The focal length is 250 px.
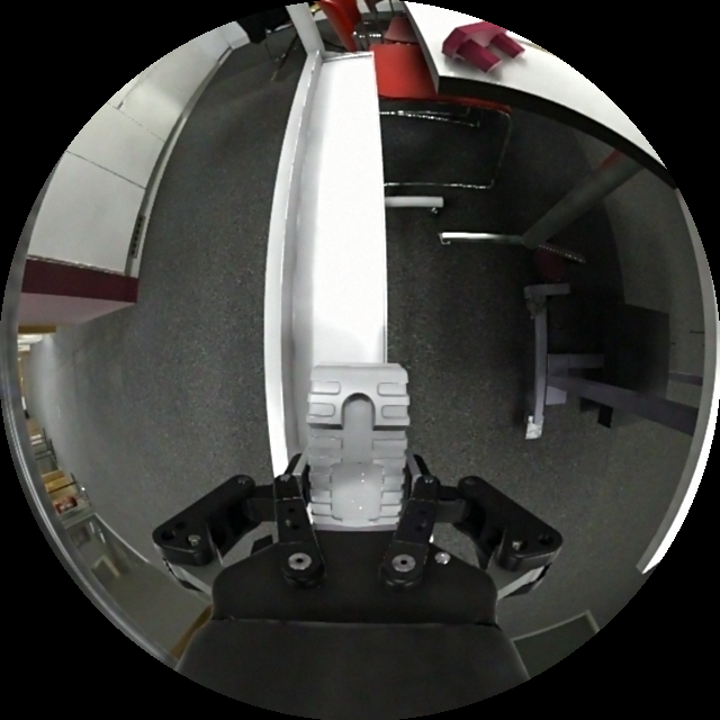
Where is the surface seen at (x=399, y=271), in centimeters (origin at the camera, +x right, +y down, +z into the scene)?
(14.5, -32.0, 85.8)

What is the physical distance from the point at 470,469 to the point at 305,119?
1102 millimetres

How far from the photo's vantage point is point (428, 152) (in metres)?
0.794

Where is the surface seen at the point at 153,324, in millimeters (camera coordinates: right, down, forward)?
(-1190, -204, 1082)

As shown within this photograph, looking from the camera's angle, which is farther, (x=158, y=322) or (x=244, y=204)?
(x=158, y=322)

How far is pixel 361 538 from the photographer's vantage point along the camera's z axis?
0.069 meters

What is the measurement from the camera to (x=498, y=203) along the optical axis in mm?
768

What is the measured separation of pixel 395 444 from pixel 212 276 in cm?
120.7

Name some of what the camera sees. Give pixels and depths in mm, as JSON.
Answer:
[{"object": "grey arched block", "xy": [366, 406], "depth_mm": 132}, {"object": "red chair", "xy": [399, 80], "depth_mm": 392}]

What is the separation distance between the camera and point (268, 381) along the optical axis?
0.204m

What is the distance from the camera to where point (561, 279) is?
2.452ft

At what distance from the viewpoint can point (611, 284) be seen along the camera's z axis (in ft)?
2.269

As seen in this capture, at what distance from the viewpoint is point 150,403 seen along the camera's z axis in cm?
113.0

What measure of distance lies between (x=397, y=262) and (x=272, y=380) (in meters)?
0.782

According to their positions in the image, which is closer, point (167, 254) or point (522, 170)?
point (522, 170)

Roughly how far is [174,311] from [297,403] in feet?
4.169

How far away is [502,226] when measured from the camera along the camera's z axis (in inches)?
30.57
